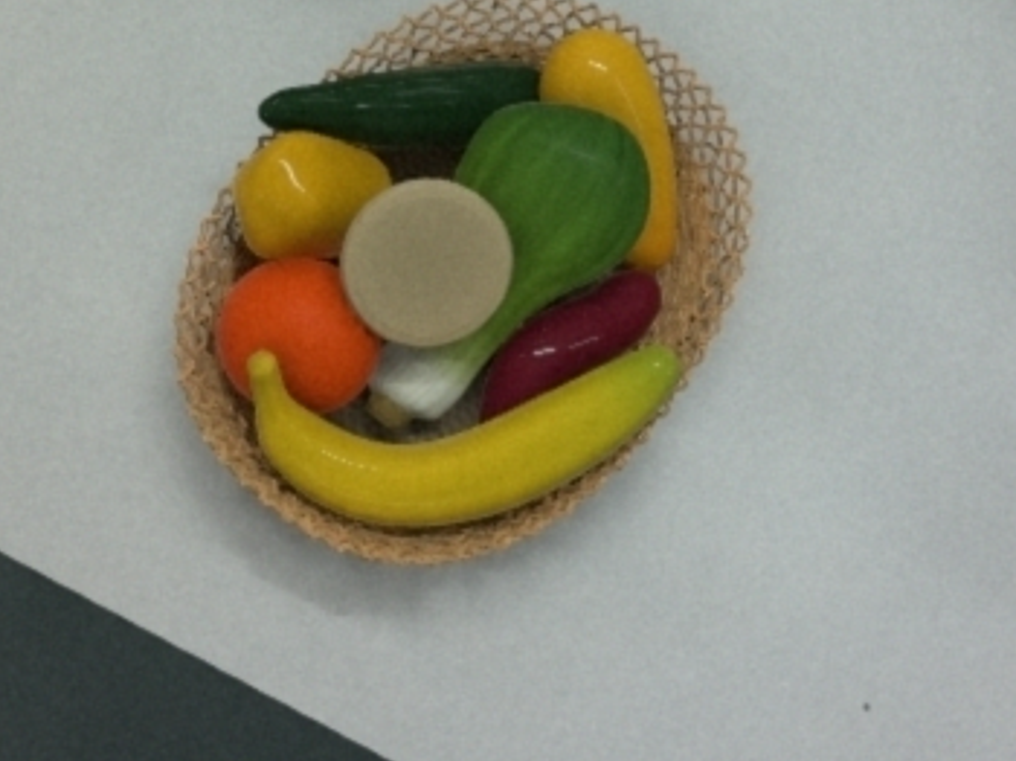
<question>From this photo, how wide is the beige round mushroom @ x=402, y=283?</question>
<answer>0.079 m</answer>
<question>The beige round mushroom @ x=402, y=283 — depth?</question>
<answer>0.547 m</answer>
